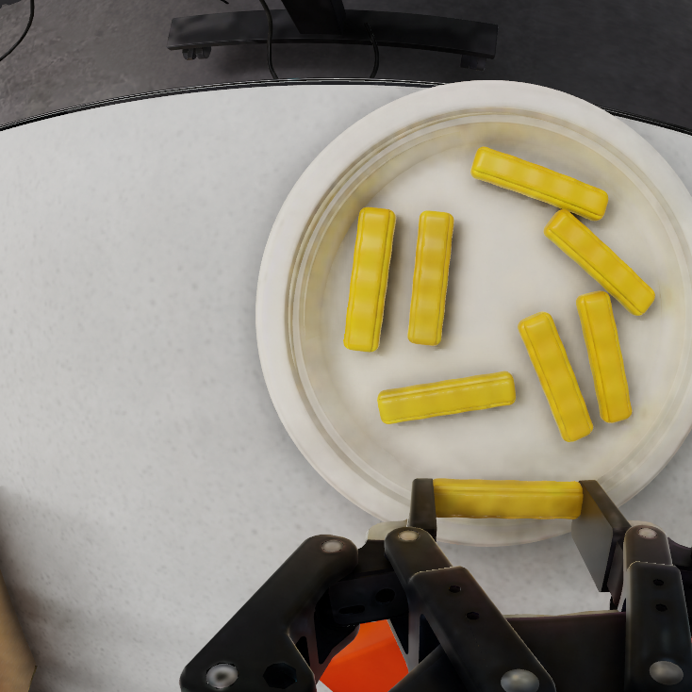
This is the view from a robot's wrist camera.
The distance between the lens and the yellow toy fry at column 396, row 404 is 19.0 cm.
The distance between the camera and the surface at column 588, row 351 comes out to 18.1 cm.
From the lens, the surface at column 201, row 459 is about 21.9 cm away.
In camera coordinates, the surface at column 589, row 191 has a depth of 16.8 cm.
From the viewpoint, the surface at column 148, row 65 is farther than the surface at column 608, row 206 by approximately 87.1 cm.
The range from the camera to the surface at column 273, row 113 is 19.2 cm.
